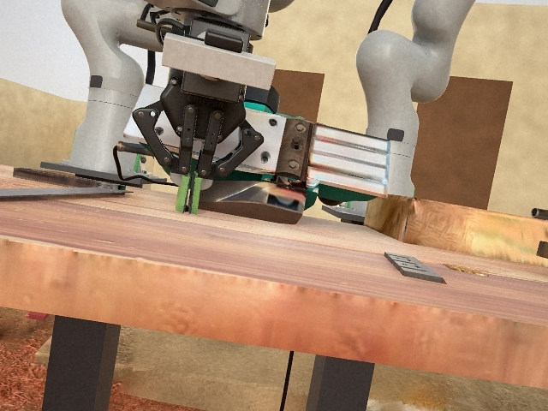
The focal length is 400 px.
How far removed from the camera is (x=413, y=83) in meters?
0.853

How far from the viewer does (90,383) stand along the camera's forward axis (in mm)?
904

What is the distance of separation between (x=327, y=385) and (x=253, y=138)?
716 millimetres

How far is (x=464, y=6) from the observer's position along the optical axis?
2.616 ft

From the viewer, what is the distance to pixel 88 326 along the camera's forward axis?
89.5 centimetres

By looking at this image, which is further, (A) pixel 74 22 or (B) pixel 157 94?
(A) pixel 74 22

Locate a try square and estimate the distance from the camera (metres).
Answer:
[65,180], 0.467 metres

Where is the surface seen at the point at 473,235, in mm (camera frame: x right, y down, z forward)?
(244, 36, 496)

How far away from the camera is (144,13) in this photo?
37.7 centimetres

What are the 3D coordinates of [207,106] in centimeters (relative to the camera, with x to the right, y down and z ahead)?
(-6.4, -9.6, 39.1)

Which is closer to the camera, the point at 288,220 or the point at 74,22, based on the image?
the point at 288,220

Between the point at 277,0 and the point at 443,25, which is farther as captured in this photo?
the point at 443,25

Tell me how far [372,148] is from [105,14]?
63.9cm

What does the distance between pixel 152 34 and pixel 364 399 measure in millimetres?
928

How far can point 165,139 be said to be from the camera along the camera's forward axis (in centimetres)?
44.8

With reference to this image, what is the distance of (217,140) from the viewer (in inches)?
15.56

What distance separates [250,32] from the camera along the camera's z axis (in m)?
0.372

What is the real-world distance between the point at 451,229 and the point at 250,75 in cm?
33.0

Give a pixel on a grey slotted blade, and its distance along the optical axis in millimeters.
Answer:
[402,265], 287 millimeters
